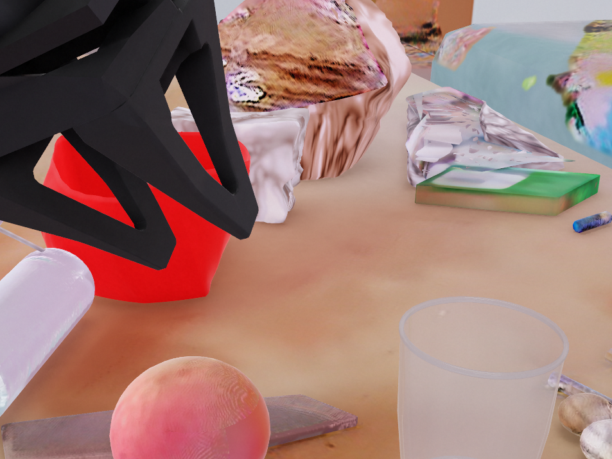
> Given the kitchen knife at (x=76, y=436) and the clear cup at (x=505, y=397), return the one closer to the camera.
clear cup
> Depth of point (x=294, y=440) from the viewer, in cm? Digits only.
50.3
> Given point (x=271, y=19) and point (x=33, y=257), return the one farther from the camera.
point (x=271, y=19)
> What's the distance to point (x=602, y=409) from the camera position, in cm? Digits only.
50.8
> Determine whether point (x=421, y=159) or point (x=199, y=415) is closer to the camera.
point (x=199, y=415)
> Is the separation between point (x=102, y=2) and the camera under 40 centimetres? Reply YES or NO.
YES.
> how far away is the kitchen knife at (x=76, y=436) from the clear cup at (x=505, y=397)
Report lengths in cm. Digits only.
22.7
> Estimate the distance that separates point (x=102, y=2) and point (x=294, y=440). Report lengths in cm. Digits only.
32.8
